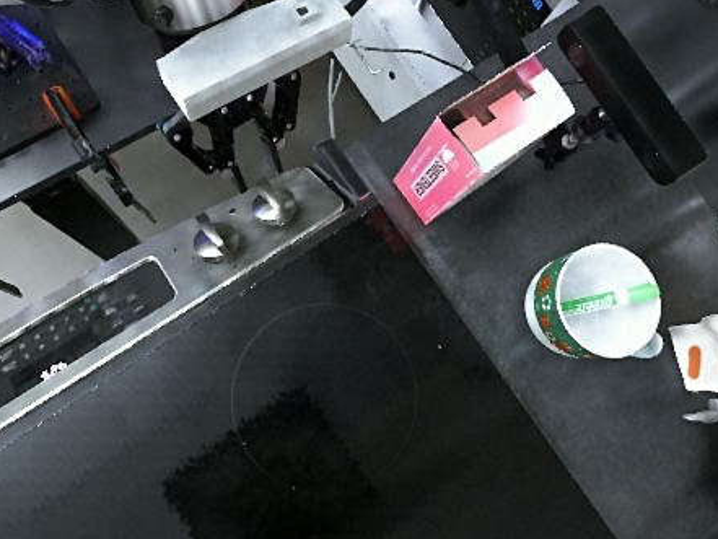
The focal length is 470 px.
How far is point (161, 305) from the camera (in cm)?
51.9
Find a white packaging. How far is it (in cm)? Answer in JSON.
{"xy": [710, 337], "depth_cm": 59.1}
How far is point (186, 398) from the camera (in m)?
0.49
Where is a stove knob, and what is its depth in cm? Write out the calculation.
Location: (275, 202)
Endpoints: (254, 199), (296, 206)
Size in the image = √((296 − 254)² + (206 − 199)²) = 43 px
Real size ≈ 5.1 cm
Distance = focal length × real size / size in the image = 470 × 5.1 / 43 = 55.7 cm
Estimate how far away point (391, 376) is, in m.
0.53
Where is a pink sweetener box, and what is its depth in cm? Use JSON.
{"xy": [448, 162], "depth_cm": 45.3}
